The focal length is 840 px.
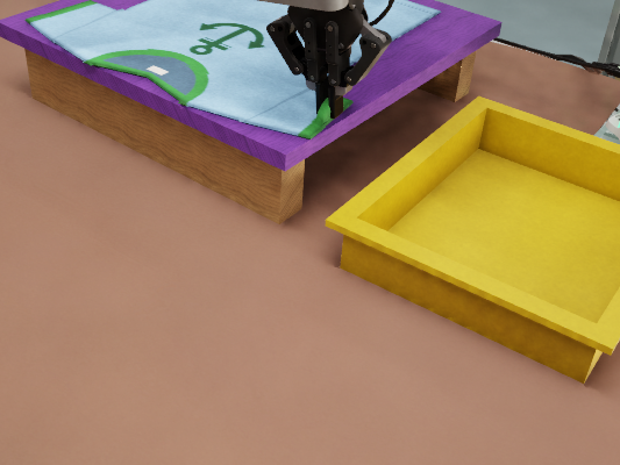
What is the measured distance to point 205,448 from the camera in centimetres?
66.9

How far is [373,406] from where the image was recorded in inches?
28.16

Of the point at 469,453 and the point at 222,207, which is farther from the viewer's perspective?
the point at 222,207

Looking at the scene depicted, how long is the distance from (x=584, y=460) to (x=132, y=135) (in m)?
0.62

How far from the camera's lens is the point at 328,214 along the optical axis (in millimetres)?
940

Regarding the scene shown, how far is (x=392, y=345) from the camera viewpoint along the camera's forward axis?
776mm

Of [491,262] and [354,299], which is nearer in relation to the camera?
[354,299]

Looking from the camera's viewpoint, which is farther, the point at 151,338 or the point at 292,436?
the point at 151,338

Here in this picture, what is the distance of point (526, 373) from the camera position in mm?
758

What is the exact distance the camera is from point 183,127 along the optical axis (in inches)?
37.14

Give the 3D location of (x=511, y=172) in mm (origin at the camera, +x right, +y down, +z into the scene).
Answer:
(247, -73, 1028)

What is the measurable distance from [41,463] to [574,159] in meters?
0.68

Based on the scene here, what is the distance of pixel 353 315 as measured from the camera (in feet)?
2.65

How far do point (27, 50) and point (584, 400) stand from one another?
78.0cm

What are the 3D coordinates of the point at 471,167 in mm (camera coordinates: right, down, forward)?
(199, -79, 1031)

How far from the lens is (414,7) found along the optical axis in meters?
1.15

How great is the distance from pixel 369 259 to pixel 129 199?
0.943 feet

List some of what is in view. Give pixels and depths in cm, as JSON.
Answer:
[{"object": "tub", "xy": [517, 197], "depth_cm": 98.4}, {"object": "low rectangular platform", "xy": [194, 140], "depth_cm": 94.1}]
